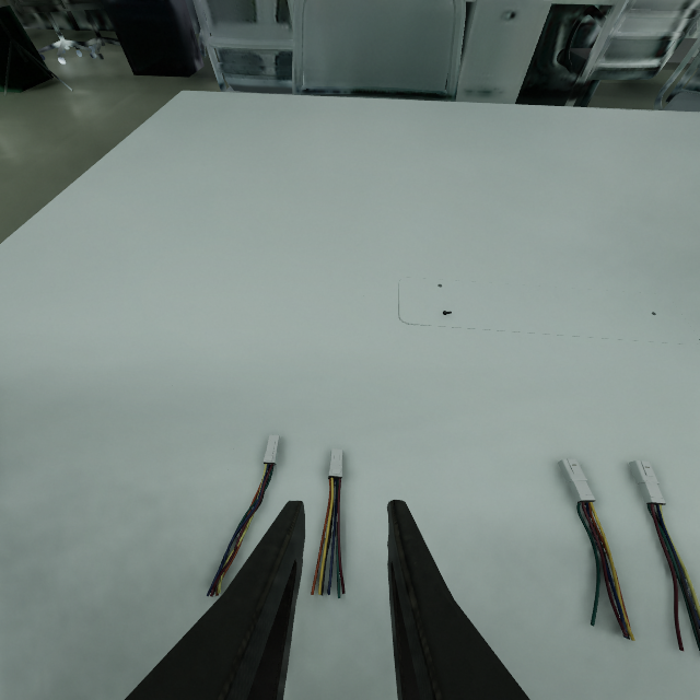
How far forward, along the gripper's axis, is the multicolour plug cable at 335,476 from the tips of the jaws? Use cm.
8.1 centimeters.
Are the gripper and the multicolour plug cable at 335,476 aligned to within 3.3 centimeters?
Nope.
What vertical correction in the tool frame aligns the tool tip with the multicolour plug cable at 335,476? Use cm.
Down by 7.5 centimeters.
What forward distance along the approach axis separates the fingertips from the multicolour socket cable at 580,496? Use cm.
7.6 centimeters.
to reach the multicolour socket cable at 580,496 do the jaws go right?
Yep.
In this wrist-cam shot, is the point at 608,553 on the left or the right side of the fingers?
Right.
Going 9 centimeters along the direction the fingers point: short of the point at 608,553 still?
Nope.
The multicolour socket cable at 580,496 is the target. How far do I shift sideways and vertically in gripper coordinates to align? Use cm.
Right by 14.9 centimeters, down by 8.1 centimeters.
